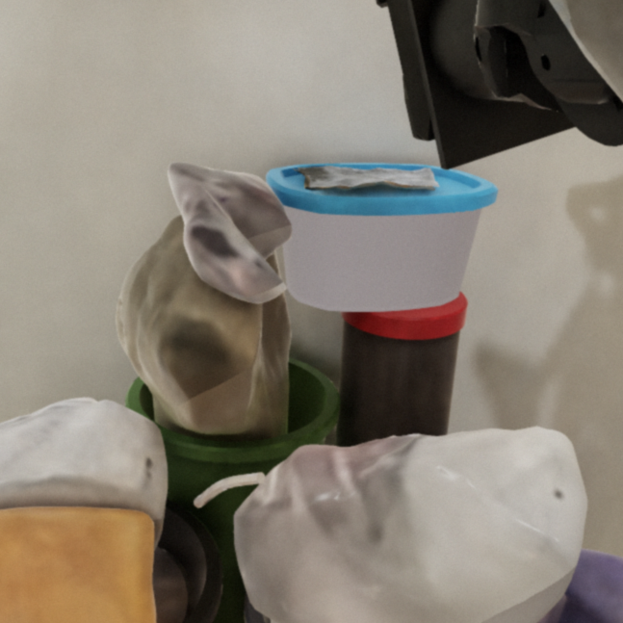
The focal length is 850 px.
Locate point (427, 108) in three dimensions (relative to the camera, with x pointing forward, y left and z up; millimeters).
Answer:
(375, -51, 89)

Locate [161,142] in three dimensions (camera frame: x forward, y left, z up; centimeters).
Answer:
(64.1, 11.4, 12.8)

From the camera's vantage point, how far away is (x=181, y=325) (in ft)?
1.553

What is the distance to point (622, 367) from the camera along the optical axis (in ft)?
2.502

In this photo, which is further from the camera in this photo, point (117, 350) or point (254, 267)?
point (117, 350)

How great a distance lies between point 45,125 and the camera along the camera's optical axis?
0.626 meters

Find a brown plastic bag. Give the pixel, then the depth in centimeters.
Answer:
(213,337), 46.9 centimeters

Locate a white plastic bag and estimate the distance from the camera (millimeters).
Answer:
(433, 562), 436 millimeters

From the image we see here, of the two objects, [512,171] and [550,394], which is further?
[550,394]

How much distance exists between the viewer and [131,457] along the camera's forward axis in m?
0.507

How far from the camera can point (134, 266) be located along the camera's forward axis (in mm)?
549

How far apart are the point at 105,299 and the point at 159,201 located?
0.306ft

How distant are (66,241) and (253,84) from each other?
0.621ft

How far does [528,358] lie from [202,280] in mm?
370

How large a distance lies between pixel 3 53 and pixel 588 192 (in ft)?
1.524

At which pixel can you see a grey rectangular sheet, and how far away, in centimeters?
[416, 179], 60.5 centimeters

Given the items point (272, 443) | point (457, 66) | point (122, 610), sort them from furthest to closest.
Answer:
1. point (272, 443)
2. point (122, 610)
3. point (457, 66)

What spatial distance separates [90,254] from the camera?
666mm

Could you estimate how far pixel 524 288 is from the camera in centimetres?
72.2

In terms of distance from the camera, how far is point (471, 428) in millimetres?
768
